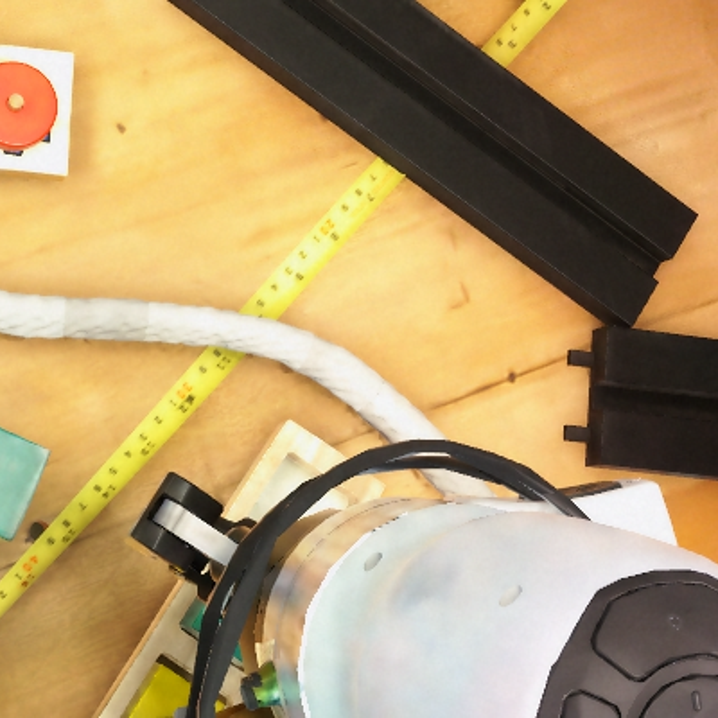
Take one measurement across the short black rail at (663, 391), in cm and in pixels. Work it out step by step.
Real span ≈ 6.5 cm
Edge pixels: (655, 473), (670, 334)
Span in the image = √((670 - 655)² + (473 - 334)²) = 140 px
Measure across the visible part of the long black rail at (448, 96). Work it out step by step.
Real span ≈ 6.7 cm
Edge pixels: (395, 170), (482, 52)
Span in the image = √((482 - 395)² + (170 - 52)²) = 147 px
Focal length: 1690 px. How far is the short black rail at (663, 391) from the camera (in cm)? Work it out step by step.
Depth = focal length × real span / span in the image = 1690 × 6.5 / 140 = 78.5 cm
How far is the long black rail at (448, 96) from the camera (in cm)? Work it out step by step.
Depth = focal length × real span / span in the image = 1690 × 6.7 / 147 = 77.0 cm
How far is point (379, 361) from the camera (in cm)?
75.3
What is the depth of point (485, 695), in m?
0.35
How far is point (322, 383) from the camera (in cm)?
73.4
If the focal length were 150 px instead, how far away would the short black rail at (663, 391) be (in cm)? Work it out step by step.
Depth = focal length × real span / span in the image = 150 × 6.5 / 140 = 7.0 cm
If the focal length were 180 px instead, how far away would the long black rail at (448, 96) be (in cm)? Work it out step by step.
Depth = focal length × real span / span in the image = 180 × 6.7 / 147 = 8.2 cm
